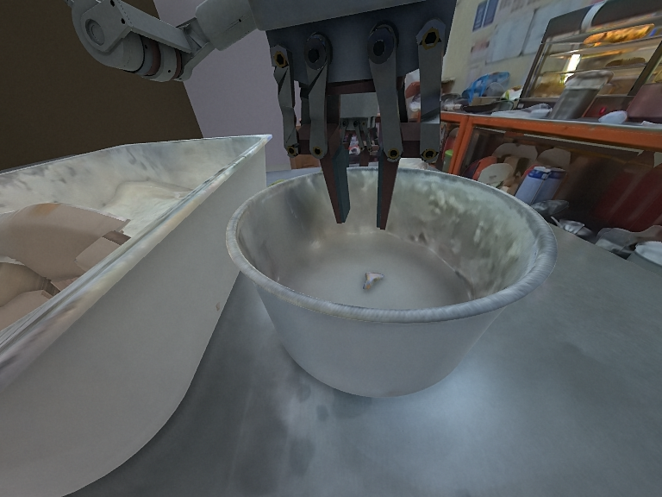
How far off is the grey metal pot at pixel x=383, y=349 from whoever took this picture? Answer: Depth: 111 millimeters.
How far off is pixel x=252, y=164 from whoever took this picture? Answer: Depth: 338 millimeters.
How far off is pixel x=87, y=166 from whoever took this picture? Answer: Depth: 365 millimeters.
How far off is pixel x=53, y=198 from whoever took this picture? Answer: Depth: 313 millimeters.
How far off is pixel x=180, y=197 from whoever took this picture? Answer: Depth: 437 millimeters.
